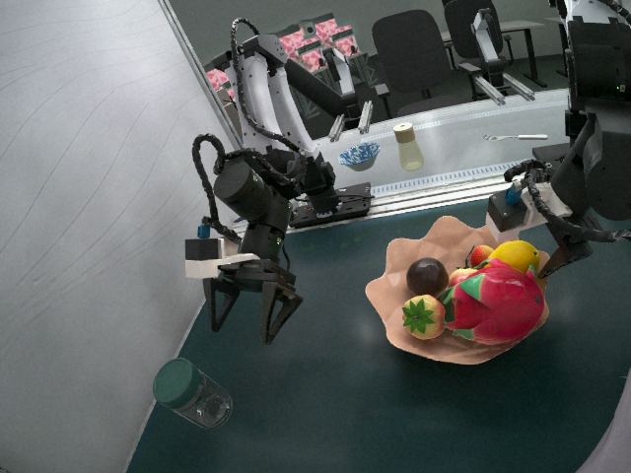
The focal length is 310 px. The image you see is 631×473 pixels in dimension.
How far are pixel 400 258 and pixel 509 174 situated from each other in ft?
0.81

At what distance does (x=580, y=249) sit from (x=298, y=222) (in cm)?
57.7

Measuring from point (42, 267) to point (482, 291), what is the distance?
2.052 ft

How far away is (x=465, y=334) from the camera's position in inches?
11.68

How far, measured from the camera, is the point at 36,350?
33.6 centimetres

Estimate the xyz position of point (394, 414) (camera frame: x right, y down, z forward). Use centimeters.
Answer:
(9.7, 21.7, 33.1)

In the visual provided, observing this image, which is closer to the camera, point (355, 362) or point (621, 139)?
point (621, 139)

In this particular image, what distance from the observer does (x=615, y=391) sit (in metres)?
0.21

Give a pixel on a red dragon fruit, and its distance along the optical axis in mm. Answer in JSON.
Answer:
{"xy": [505, 293], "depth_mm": 264}

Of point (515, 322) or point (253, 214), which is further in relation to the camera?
point (253, 214)

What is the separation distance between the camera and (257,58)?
447 millimetres

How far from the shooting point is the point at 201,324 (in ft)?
1.97

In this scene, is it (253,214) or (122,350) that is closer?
(253,214)

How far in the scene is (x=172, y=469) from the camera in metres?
0.35

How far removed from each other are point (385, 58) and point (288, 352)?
1.98 metres

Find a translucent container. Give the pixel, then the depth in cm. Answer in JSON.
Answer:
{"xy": [414, 155], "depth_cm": 70.4}

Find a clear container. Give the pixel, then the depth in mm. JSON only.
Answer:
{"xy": [208, 408], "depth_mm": 371}

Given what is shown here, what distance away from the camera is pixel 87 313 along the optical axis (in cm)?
44.3

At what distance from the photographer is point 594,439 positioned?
18.9cm

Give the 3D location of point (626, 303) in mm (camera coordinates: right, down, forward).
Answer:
(431, 92, 272)
